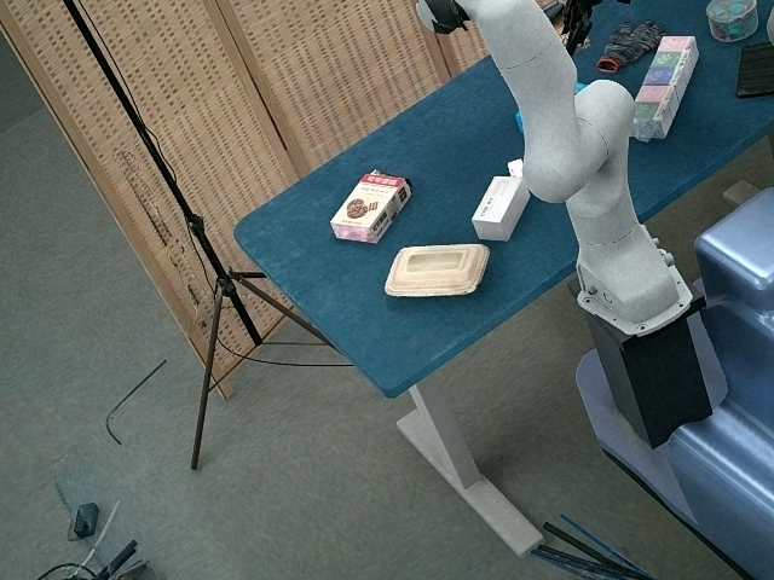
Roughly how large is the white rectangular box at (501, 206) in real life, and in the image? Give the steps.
Actual span ≈ 14.1 cm
Opposite edges: (485, 239), (516, 177)
Span in the image = √((516 - 485)² + (239 - 177)²) = 69 px
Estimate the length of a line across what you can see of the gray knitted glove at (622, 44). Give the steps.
Actual span ≈ 14.5 cm
Opposite edges: (602, 56), (658, 24)
Span in the image = √((658 - 602)² + (56 - 24)²) = 64 px
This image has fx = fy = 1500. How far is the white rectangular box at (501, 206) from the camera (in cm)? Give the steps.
Distance from the camera = focal length · actual span / span in the image = 1500 · 14.1 / 69 = 306.5 cm
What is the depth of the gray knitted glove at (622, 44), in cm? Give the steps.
Distance from the camera = focal length · actual span / span in the image = 1500 · 14.5 / 64 = 339.8 cm
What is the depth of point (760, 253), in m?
2.657
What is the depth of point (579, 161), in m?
2.451
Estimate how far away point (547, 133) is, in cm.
244.1
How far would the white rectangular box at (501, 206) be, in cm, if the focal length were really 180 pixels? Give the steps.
Distance from the camera = focal length · actual span / span in the image = 180 · 14.1 / 69 = 36.8 cm
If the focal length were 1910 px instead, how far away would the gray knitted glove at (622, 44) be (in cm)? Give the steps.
Distance from the camera = focal length · actual span / span in the image = 1910 · 14.5 / 64 = 432.7 cm
